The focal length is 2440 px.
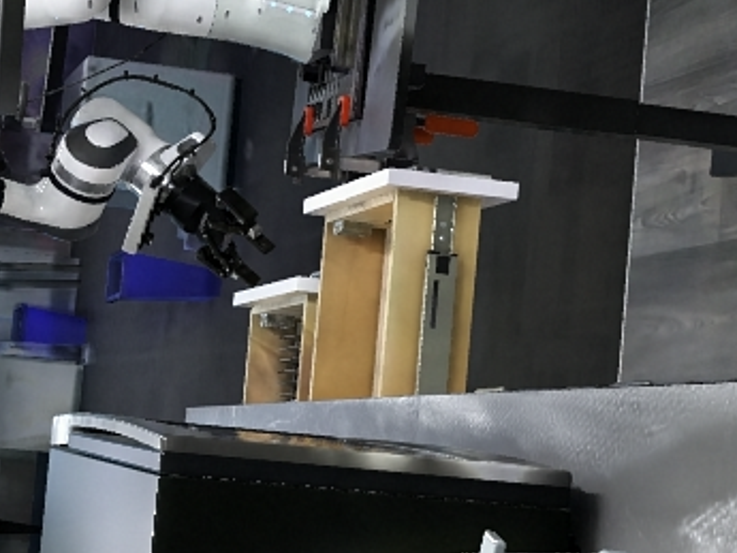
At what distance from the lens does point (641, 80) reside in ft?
14.228

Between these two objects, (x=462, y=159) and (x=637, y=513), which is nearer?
(x=637, y=513)

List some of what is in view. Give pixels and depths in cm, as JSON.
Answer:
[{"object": "robot desk", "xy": [345, 103], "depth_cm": 320.5}]

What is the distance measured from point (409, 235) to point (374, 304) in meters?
0.346

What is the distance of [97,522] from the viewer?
202.9cm

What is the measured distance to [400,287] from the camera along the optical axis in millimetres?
2812

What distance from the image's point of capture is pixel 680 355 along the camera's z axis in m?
4.033

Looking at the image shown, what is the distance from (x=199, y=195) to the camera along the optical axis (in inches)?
135.43

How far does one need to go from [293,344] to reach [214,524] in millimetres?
1762

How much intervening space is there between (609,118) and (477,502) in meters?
1.594

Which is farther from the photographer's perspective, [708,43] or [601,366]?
[601,366]

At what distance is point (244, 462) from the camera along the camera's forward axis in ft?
5.874

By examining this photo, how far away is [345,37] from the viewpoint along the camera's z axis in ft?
10.515

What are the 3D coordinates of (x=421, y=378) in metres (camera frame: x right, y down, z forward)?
(0.061, 0.118, 2.801)

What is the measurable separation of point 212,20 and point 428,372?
67.9 centimetres

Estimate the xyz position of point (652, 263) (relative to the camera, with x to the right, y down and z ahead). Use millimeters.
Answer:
(488, -22, 4198)

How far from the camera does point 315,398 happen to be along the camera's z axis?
312.4 cm

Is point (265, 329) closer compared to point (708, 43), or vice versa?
point (265, 329)
